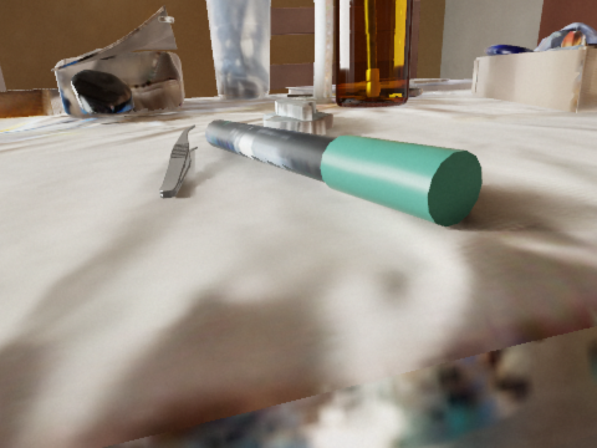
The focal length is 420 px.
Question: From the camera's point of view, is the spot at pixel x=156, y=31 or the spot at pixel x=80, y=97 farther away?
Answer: the spot at pixel x=156, y=31

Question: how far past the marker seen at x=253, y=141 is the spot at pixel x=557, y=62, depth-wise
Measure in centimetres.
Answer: approximately 14.5 cm

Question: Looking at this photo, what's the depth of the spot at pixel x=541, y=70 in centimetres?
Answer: approximately 31.5 cm

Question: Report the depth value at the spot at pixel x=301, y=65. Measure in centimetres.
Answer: approximately 108.1 cm

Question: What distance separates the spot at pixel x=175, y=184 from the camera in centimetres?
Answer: approximately 12.0 cm

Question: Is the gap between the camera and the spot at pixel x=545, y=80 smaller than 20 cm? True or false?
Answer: false

